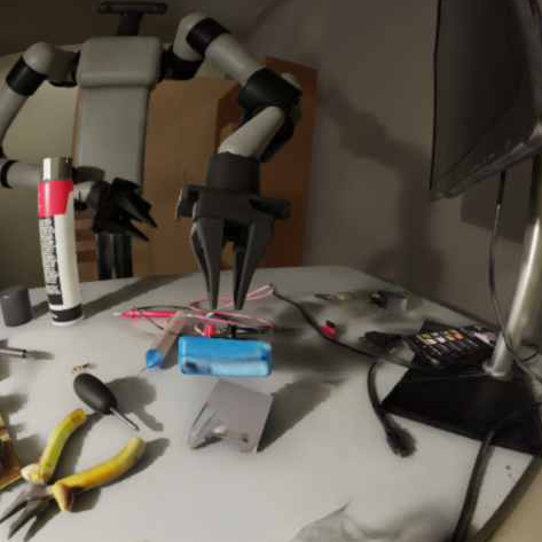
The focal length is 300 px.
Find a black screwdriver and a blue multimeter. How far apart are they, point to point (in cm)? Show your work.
Black screwdriver: at (89, 387), depth ~ 21.1 cm
Blue multimeter: at (201, 356), depth ~ 19.7 cm
Difference across the image ~ 11.0 cm
Depth difference = 21.1 - 19.7 = 1.4 cm
Total distance = sqrt(difference across the image**2 + depth difference**2) = sqrt(11.0**2 + 1.4**2) = 11.1 cm
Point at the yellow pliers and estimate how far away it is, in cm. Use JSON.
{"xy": [62, 492], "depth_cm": 12.6}
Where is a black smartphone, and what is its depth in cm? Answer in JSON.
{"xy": [465, 342], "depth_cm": 34.3}
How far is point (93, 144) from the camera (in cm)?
50.5
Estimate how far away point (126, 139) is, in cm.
53.4
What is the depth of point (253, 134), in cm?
25.1
